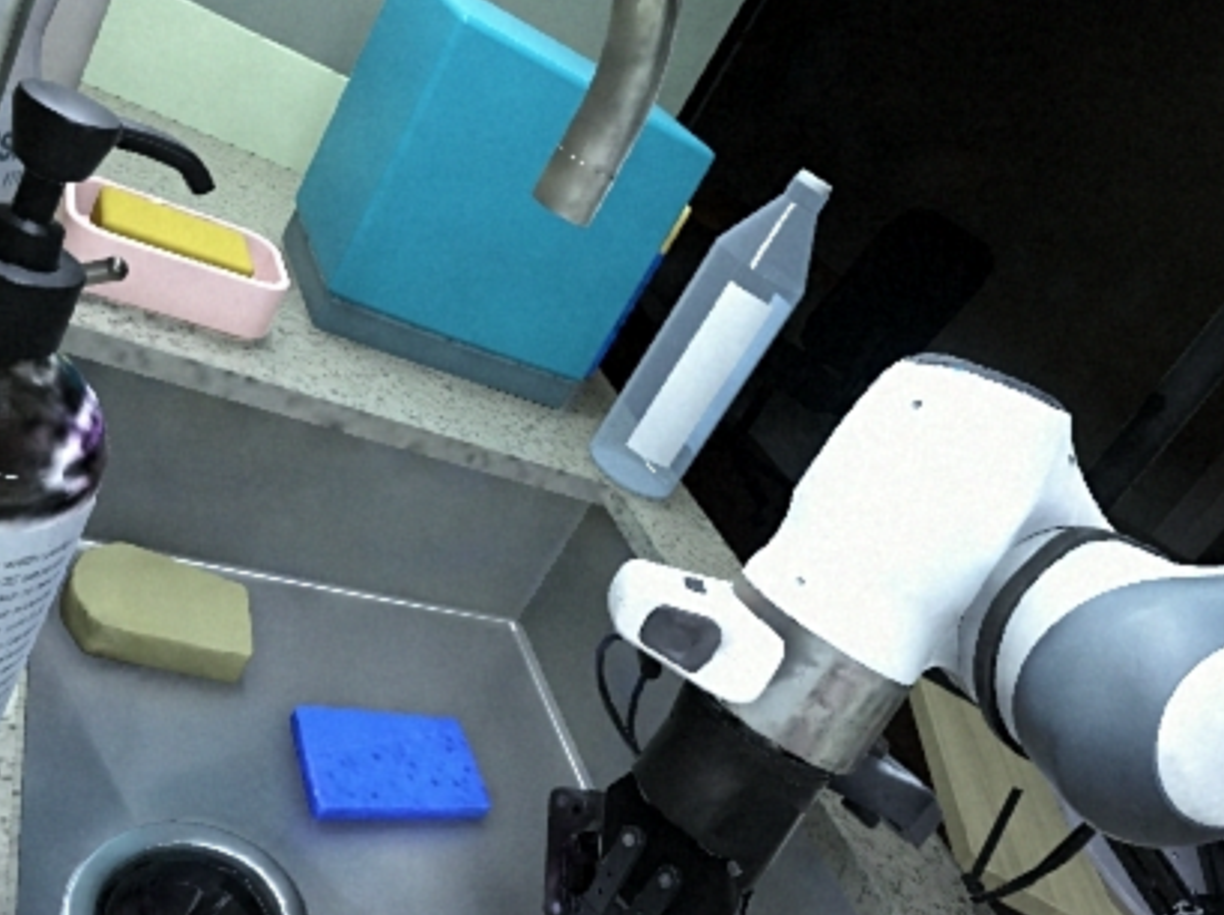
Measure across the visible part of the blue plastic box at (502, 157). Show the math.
True span ≈ 25.0 cm
Opposite edges: (389, 354), (565, 48)
Span in pixels = √((565 − 389)² + (354 − 48)²) = 353 px
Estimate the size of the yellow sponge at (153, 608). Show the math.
True span ≈ 10.6 cm
Opposite edges: (63, 590), (251, 628)
Span in pixels = √((251 − 63)² + (628 − 590)²) = 192 px
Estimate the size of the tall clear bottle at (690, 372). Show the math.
True span ≈ 25.8 cm
Opposite edges: (619, 483), (816, 178)
Span in pixels = √((816 − 619)² + (483 − 178)²) = 363 px
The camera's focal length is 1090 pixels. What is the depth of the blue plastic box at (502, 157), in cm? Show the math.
Depth = focal length × true span ÷ span in pixels = 1090 × 25.0 ÷ 353 = 77.2 cm
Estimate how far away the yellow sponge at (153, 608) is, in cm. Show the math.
Depth = focal length × true span ÷ span in pixels = 1090 × 10.6 ÷ 192 = 60.2 cm
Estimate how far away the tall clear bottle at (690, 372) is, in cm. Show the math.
Depth = focal length × true span ÷ span in pixels = 1090 × 25.8 ÷ 363 = 77.5 cm
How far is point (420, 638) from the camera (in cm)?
79.5
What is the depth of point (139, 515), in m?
0.690
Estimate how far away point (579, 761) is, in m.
0.763
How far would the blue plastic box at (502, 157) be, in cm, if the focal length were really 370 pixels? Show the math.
Depth = focal length × true span ÷ span in pixels = 370 × 25.0 ÷ 353 = 26.2 cm
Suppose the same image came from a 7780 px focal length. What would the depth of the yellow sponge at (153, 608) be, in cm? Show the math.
Depth = focal length × true span ÷ span in pixels = 7780 × 10.6 ÷ 192 = 429.5 cm
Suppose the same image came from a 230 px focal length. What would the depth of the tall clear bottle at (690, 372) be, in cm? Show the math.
Depth = focal length × true span ÷ span in pixels = 230 × 25.8 ÷ 363 = 16.3 cm
